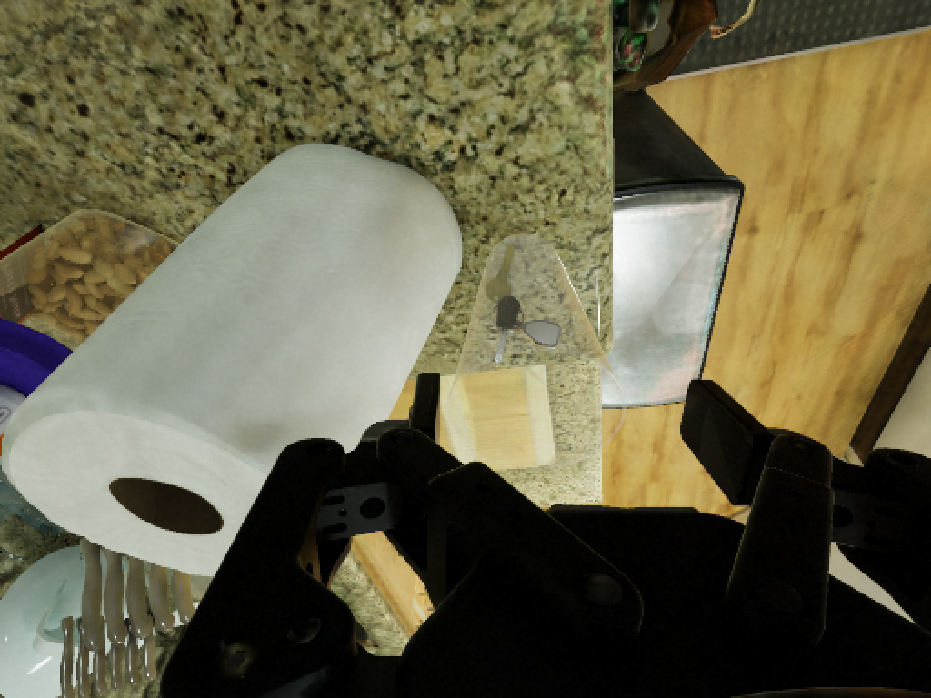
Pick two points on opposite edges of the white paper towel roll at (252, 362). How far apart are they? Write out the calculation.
Actual size ≈ 30.5 cm
Opposite edges: (80, 535), (431, 183)
Size in pixels = √((431 - 80)² + (535 - 183)²) = 497 px
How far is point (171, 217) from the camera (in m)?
0.432
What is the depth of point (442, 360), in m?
0.528
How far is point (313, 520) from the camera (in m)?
0.091
